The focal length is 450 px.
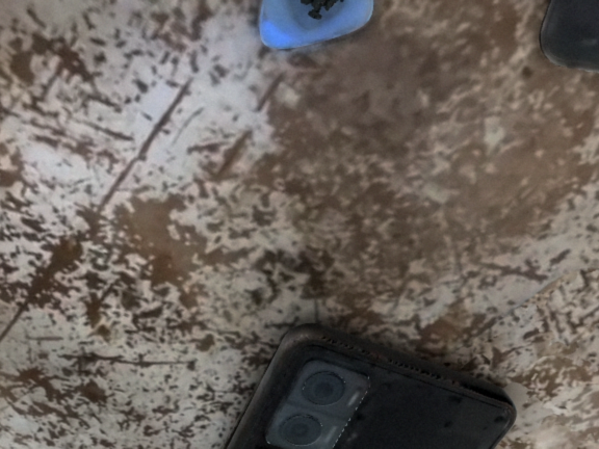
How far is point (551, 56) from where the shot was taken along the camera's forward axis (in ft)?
0.332

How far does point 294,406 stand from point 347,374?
17 mm

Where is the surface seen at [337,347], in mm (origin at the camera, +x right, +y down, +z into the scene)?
(10, 32, 119)

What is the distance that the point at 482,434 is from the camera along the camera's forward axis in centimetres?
13.5

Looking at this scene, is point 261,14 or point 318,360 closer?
point 261,14

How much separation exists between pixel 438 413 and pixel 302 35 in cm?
10.6

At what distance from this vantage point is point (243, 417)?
0.132 metres

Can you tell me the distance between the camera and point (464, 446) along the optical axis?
0.445ft

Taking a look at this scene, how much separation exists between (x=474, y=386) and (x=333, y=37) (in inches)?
3.89

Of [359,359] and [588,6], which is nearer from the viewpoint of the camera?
[588,6]

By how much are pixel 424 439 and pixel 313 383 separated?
0.040 meters

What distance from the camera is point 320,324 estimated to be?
12.2cm

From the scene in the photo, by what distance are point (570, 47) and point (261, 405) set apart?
4.44 inches

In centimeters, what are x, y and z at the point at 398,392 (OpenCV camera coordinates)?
(2.7, 4.6, 12.6)

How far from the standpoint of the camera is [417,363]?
127 mm

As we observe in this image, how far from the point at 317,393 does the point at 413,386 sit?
26mm

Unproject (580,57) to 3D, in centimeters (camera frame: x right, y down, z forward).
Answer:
(5.9, -3.6, 10.2)

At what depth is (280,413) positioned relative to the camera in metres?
0.124

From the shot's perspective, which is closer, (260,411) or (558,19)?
(558,19)

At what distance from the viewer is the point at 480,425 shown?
133 mm

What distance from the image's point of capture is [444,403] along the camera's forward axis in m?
0.129
